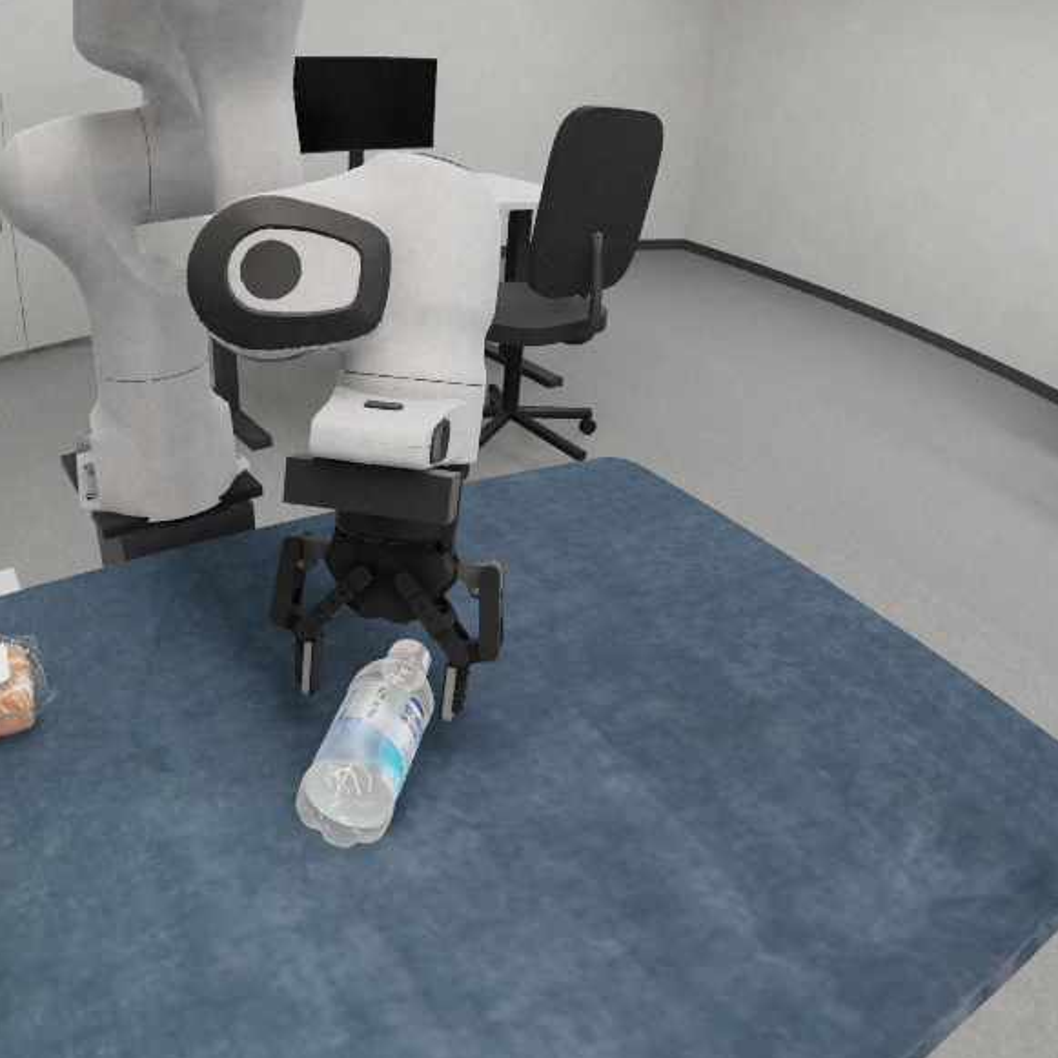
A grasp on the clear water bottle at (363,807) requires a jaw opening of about 5.4 cm.
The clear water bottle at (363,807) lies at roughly 49.5 cm from the camera.
